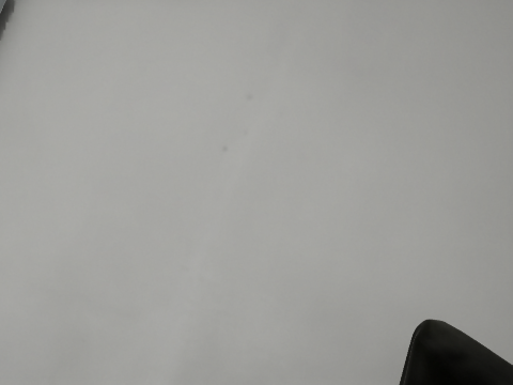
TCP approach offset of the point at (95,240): 17 centimetres
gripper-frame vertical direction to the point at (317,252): down
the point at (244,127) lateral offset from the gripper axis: 3 centimetres to the right
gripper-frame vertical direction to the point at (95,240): down
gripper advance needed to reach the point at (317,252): 16 centimetres
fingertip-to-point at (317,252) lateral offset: 6 centimetres to the right
